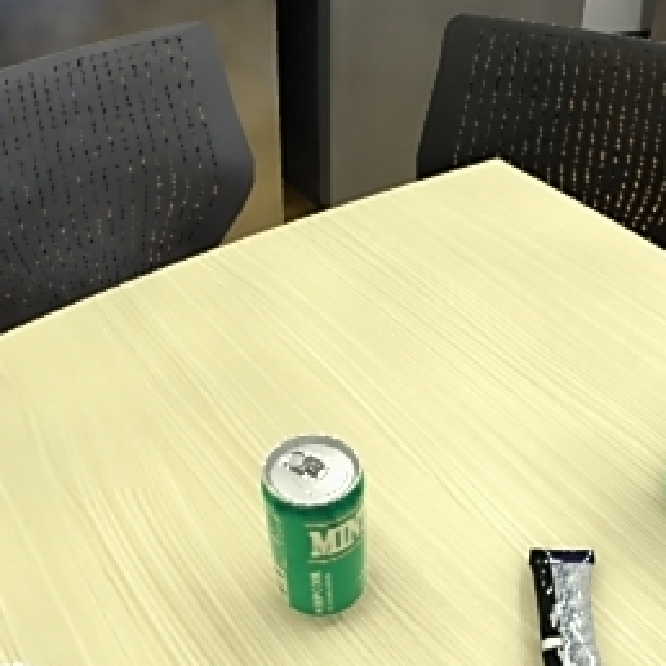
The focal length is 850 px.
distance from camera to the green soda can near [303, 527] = 44.3 centimeters
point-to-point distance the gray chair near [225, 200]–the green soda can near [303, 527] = 79.5 centimeters
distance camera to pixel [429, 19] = 206.3 centimeters
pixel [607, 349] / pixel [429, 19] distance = 157.9 centimeters
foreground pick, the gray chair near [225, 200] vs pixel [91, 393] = pixel [91, 393]
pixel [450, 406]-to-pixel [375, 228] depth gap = 23.0 centimeters
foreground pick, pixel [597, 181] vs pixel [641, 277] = pixel [641, 277]
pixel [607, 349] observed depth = 70.7 centimeters
